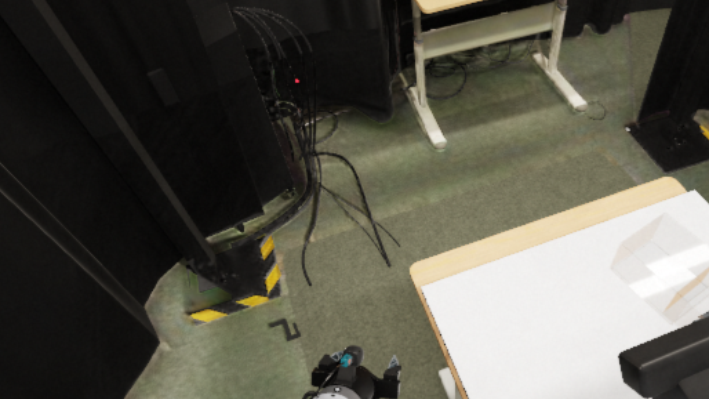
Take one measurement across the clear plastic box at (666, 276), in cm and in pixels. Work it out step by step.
Physical size ~ 18.8 cm
Opposite edges: (645, 302), (700, 239)
Size in pixels = sqrt((700 - 645)**2 + (302 - 239)**2) = 84 px
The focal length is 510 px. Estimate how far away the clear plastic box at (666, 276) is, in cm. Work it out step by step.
Distance = focal length * physical size / size in pixels = 510 * 18.8 / 84 = 114.1 cm
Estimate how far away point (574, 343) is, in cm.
114.9
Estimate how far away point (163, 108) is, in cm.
170.4
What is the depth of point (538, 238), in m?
1.354
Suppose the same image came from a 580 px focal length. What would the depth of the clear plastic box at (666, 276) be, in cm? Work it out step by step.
Distance = focal length * physical size / size in pixels = 580 * 18.8 / 84 = 129.8 cm
